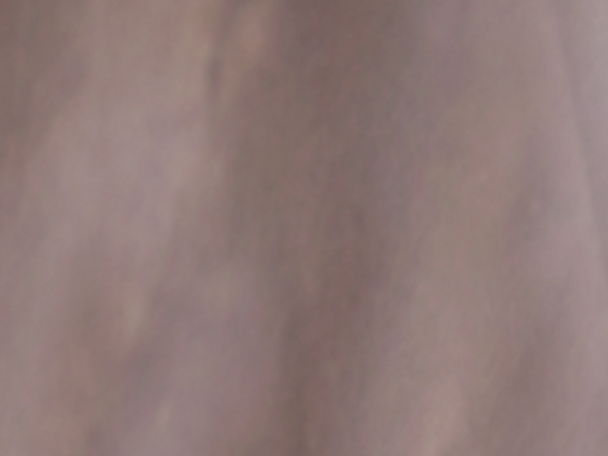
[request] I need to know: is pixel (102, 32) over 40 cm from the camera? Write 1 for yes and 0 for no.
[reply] 1
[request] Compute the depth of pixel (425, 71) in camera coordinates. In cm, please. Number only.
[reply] 93.9
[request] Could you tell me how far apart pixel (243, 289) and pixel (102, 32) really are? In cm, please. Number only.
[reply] 7.6
